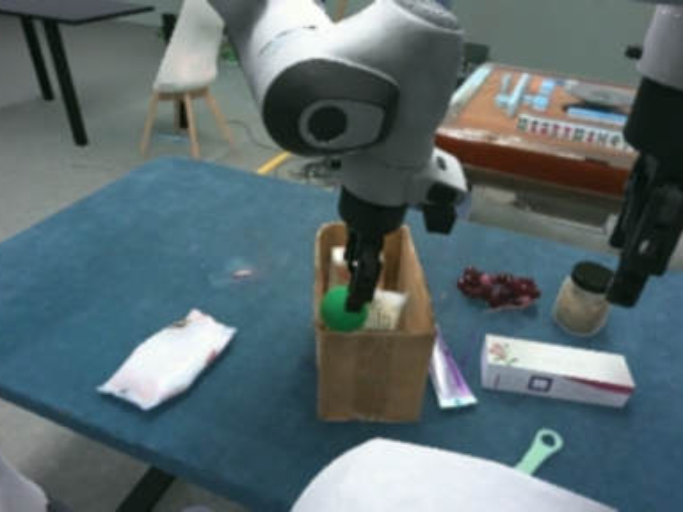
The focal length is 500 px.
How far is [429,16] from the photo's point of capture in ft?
1.26

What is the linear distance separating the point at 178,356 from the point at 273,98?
0.43 m

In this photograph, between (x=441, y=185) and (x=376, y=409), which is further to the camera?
(x=376, y=409)

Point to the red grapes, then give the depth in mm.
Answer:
[472, 283], 846 mm

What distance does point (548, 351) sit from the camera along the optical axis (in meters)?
0.70

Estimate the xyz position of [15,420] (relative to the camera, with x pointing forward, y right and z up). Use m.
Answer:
(1.515, -0.960, -0.485)

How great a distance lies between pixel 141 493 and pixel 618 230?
1313 millimetres

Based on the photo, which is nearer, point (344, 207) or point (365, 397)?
point (344, 207)

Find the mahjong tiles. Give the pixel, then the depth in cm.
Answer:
(554, 127), 150.2 cm

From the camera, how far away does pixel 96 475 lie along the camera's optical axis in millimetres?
1379

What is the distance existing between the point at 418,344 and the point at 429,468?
0.40 m

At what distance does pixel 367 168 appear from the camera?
18.58 inches

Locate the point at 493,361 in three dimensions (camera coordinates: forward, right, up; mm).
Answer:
(676, 207, -143)

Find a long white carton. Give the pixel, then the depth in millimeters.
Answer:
(543, 368), 668 millimeters

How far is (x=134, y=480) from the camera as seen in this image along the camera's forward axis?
4.491ft

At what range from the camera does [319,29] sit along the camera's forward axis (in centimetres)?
39.9

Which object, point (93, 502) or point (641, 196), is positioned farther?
point (93, 502)

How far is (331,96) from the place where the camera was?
14.89 inches

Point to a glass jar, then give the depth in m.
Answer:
(582, 317), 0.763 m

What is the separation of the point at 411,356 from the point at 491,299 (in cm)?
31.8

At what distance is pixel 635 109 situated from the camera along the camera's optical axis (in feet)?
1.15
